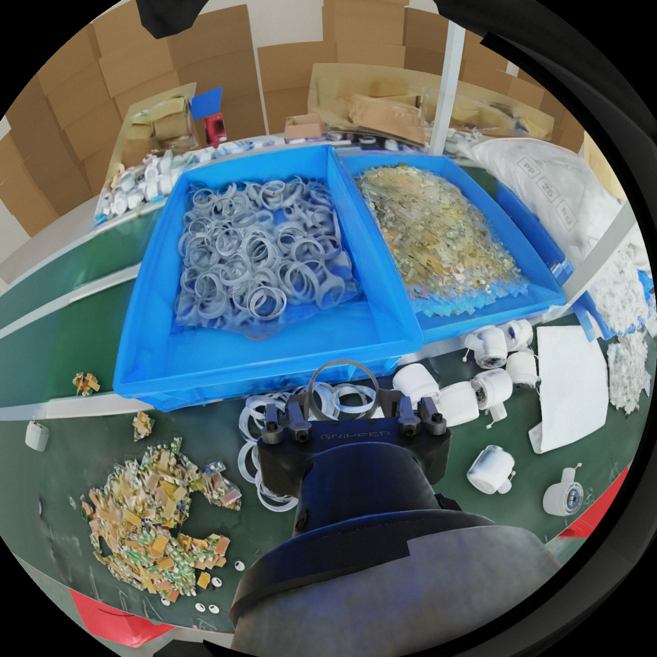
When the point at 287,185 and the white sheet located at 576,359 are compared by distance to the camera, the closer is the white sheet located at 576,359.
The range from the camera to the grey ring located at 320,414 is 8.0 inches.
The actual distance between the grey ring located at 320,414 and the point at 324,407 is close to 6.0 inches.
